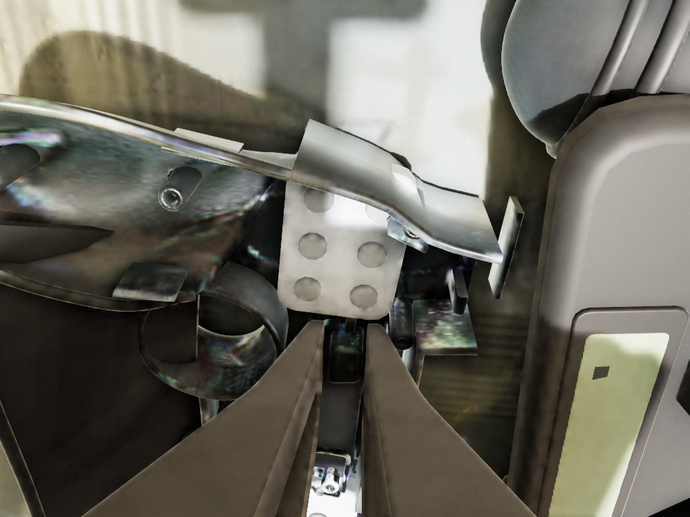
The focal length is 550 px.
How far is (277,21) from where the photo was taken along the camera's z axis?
0.092 metres

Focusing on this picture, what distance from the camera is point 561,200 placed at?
0.067m

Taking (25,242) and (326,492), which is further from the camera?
(326,492)

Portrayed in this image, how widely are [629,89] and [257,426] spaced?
0.063 metres

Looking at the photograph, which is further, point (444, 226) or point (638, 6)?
point (444, 226)

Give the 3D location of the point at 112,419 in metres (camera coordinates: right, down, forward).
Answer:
(-0.049, 0.034, 0.115)

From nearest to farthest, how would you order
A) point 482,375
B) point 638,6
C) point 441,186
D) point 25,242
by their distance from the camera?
point 638,6, point 25,242, point 441,186, point 482,375

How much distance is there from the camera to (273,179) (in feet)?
0.336

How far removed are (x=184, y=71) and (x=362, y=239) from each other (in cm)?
4.4

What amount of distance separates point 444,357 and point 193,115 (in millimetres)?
78

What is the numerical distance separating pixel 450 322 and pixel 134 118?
2.85 inches

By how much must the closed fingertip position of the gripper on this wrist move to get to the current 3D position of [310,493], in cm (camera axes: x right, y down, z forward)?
(-0.9, 4.3, 2.5)

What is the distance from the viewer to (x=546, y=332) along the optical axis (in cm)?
7.8

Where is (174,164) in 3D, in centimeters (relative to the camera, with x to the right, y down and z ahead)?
(-2.8, -1.6, 9.1)

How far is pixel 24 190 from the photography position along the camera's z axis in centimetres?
8.4

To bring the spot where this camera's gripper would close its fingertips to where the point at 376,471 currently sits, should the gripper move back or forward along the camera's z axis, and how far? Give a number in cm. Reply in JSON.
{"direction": "back", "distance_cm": 4.4}

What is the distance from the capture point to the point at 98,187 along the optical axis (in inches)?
3.50

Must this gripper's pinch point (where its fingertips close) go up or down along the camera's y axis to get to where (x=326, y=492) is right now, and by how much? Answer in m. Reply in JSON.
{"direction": "down", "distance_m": 0.040}

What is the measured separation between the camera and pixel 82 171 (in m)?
0.086

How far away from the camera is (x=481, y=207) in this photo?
0.336 feet

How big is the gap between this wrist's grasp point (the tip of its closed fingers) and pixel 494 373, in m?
0.040

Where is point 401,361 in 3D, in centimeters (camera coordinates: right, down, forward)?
(1.0, 1.8, 9.5)

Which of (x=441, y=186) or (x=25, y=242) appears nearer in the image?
(x=25, y=242)

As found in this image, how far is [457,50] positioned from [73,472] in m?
0.112

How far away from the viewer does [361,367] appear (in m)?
0.115

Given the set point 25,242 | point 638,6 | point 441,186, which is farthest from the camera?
point 441,186

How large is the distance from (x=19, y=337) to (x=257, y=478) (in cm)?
5.6
